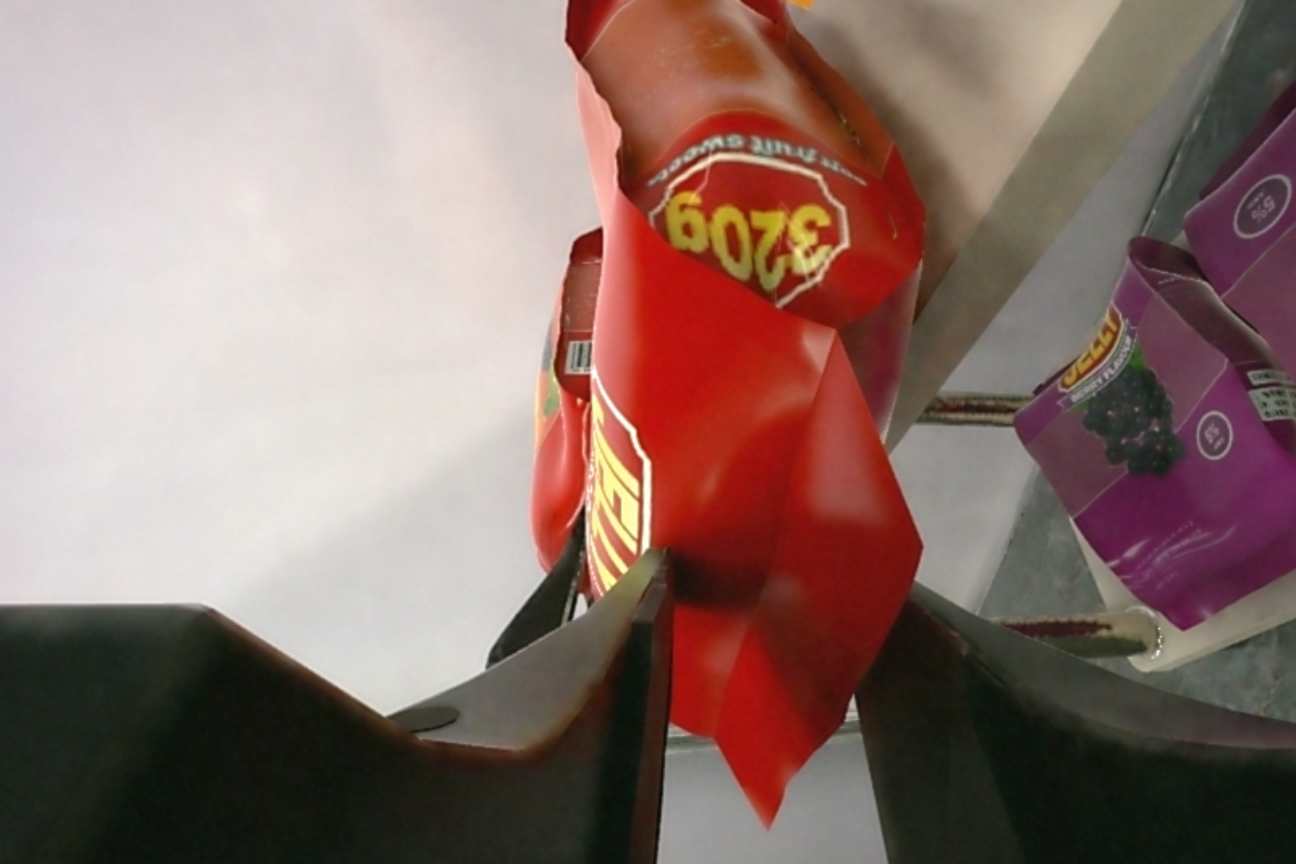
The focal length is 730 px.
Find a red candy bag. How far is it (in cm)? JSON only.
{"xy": [722, 204], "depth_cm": 10.2}
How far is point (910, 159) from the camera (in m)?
0.139
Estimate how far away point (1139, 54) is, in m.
0.095
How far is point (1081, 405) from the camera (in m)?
0.429
